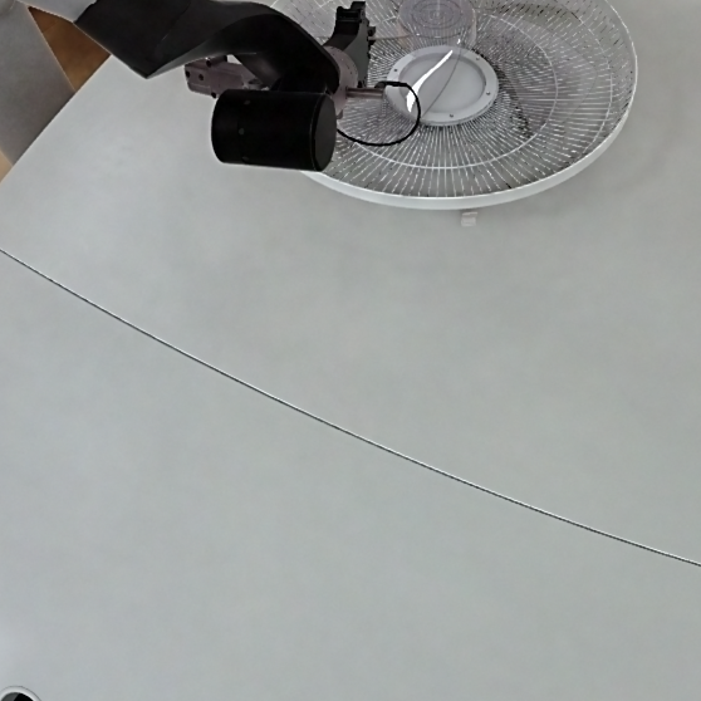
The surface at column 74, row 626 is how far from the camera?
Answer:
52.5 centimeters
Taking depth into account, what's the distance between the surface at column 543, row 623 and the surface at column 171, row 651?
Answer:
30.9 centimeters
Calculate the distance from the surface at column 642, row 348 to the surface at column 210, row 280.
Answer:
43.2 centimeters
